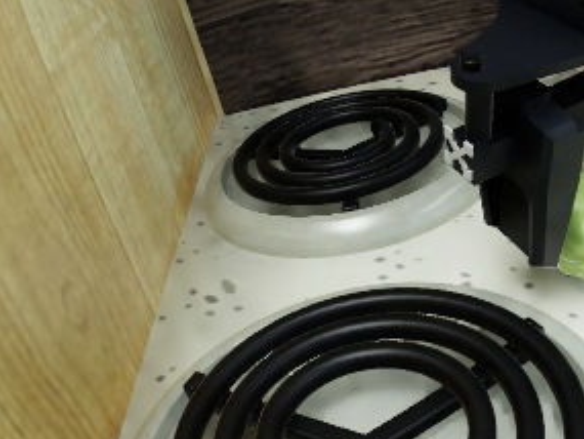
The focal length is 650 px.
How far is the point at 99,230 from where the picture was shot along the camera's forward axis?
20.3 centimetres

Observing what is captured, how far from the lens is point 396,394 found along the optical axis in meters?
0.170

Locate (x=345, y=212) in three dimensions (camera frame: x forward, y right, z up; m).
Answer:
(0.243, 0.020, 0.003)

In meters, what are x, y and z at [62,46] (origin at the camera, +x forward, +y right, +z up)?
(0.201, -0.075, 0.059)

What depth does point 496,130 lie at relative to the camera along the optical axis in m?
0.146

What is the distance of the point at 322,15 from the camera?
36.5cm

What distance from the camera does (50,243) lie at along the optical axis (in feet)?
0.559

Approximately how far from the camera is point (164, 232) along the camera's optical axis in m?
0.264

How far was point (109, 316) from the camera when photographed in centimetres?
19.8

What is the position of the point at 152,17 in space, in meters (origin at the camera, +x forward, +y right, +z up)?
(0.306, -0.067, 0.101)

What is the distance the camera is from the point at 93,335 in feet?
0.604

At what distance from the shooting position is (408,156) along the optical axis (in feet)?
0.842
